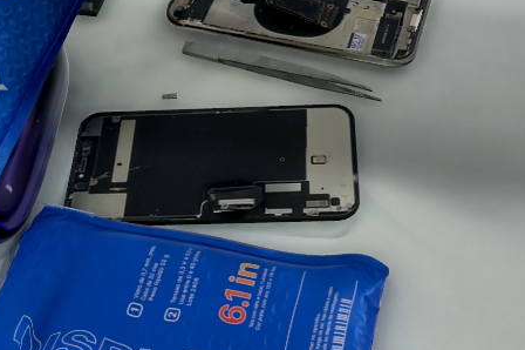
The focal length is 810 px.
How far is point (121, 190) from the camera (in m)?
0.413
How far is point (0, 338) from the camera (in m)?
0.349
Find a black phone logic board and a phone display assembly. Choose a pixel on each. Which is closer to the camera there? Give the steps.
Black phone logic board: pixel (279, 2), depth ≈ 47.5 cm
Phone display assembly: pixel (293, 172), depth ≈ 41.3 cm
Comparison: 41.3 < 47.5
Closer: phone display assembly
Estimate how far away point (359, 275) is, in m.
0.363
